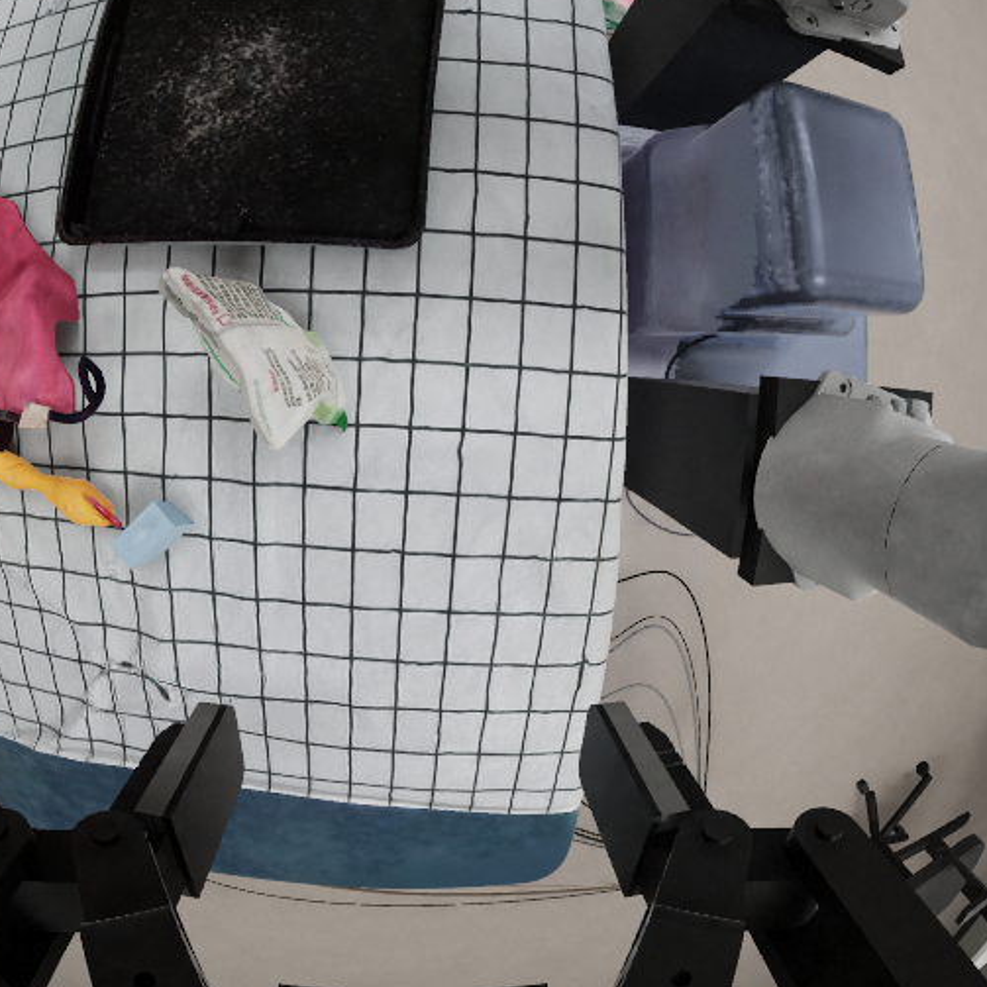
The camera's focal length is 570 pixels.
Query: Is the white bag located at 307,385 inside 0.37 m of the manipulator's finger tips? Return JSON.
Result: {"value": true}
Query: Before approaching the pink cloth located at 10,307, how far must I move horizontally and vertically to be lined up (meters)? Return JSON. Use signs: + is right and down.
Result: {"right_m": -0.307, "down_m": -0.130}
Query: Along the approach axis only, how far from the fingertips to the light blue block (meters)? Return JSON.
Result: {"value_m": 0.256}
Query: How far is it, along the gripper's heading, from the fingertips to the pink cloth located at 10,307 (meters)? Return JSON.
Result: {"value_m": 0.266}
Query: In a straight line, how far is point 940,613 from the fingertips (meters)? Return JSON.
Result: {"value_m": 0.311}
Query: How much more forward travel do the fingers need to be level with point 10,475 (meters)? Return JSON.
Result: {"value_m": 0.285}
